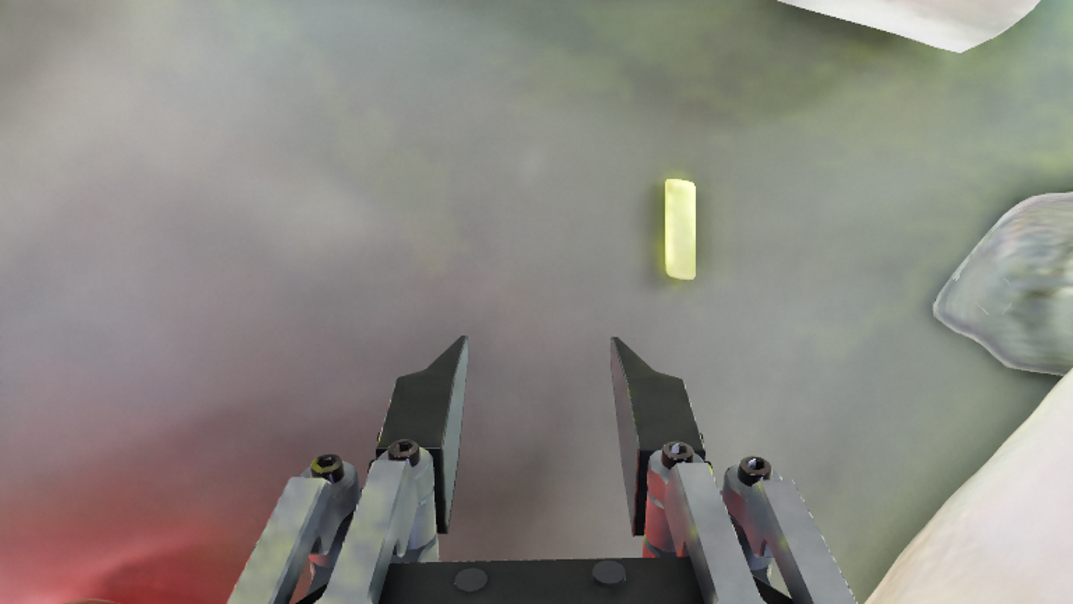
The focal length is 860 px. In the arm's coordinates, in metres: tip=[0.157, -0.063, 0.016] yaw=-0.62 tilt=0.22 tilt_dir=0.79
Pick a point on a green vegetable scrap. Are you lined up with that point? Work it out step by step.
Green vegetable scrap: pixel (685, 241)
Spot straight below the gripper: (533, 302)
Error right in the picture ≈ 0.044 m
Error up in the picture ≈ 0.019 m
Picture right, in the arm's axes = (cos(yaw), sin(yaw)) = (cos(-0.62), sin(-0.62)) = (0.814, -0.581)
Picture up, in the arm's axes = (-sin(yaw), cos(yaw)) = (0.581, 0.814)
Move = error right · picture right + error up · picture up = 0.044 · (0.814, -0.581) + 0.019 · (0.581, 0.814) = (0.047, -0.010) m
New position = tip + move = (0.157, -0.063) + (0.047, -0.010) = (0.204, -0.073) m
Distance to move = √(0.047² + (-0.010)²) = 0.048 m
Lined up (within 0.02 m)? 0.048 ≥ 0.02, so no
